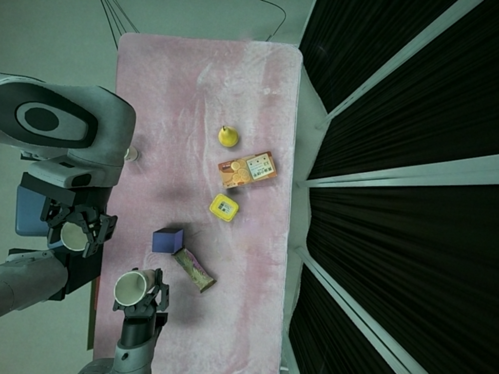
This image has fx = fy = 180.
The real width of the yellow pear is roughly 74 mm.
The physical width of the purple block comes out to 101 mm.
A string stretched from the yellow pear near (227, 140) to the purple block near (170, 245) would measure 415 mm.
